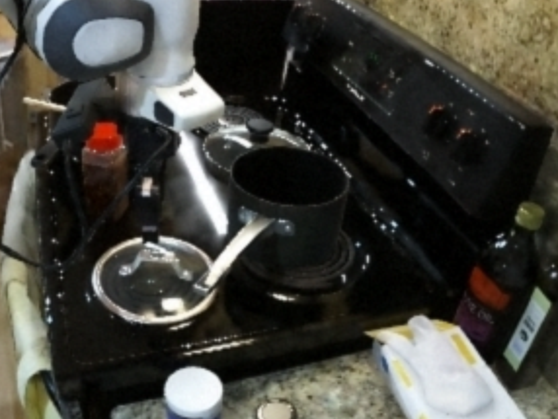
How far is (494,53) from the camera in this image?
0.840 metres

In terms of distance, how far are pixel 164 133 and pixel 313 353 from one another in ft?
1.228

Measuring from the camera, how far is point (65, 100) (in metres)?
1.134

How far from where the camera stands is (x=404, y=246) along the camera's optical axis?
943 mm

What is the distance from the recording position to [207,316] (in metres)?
0.773

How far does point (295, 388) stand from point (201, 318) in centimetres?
15.4

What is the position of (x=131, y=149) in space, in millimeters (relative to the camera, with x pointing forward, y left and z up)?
(656, 167, 69)

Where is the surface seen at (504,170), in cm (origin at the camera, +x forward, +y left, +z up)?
(73.1, -29.1, 5.4)

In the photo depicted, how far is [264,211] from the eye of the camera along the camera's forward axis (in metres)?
0.796

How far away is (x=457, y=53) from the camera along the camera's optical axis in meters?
0.924

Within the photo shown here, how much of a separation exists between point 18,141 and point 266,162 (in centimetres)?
191.5

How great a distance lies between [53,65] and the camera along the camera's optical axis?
20.68 inches

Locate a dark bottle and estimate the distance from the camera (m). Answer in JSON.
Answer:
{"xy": [545, 312], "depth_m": 0.694}

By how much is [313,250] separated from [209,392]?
27.9 cm

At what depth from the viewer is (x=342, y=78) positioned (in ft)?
3.545

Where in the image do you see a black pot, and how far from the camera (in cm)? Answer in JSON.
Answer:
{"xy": [283, 223], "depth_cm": 79.4}
